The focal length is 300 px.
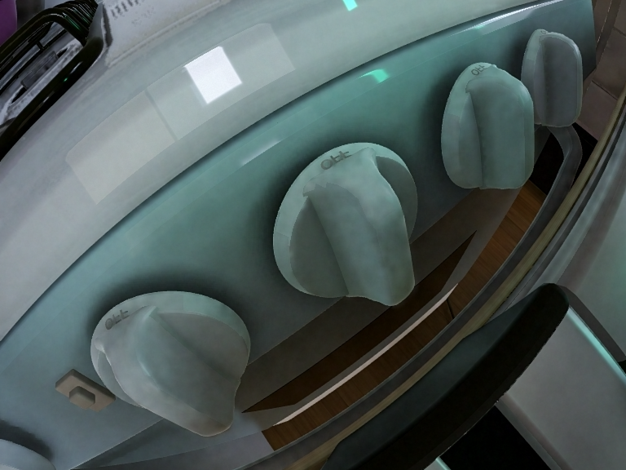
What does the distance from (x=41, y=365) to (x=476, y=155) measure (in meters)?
0.181

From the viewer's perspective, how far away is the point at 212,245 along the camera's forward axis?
8.6cm

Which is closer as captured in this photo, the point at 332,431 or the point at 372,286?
the point at 372,286

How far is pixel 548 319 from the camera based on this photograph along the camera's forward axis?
2.5cm

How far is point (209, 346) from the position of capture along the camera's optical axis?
8.3 cm

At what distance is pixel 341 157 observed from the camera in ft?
0.259

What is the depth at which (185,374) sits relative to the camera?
74 mm

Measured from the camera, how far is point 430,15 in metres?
0.080

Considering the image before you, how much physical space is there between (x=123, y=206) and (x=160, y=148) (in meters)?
0.018

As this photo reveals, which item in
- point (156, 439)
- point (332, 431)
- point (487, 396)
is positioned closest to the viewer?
point (487, 396)

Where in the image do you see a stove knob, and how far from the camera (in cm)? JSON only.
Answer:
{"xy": [488, 102], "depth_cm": 8.7}

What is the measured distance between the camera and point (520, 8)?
0.100 metres

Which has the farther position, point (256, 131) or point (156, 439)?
point (156, 439)

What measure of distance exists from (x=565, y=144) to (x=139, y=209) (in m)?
0.326

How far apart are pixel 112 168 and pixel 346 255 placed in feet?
0.225

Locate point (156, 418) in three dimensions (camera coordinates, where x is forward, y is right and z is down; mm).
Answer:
(108, -71, 83)

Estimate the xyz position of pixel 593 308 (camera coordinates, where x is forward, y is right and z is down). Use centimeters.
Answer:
(2.4, 3.3, 0.9)

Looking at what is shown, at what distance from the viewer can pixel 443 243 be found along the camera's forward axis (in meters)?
0.251
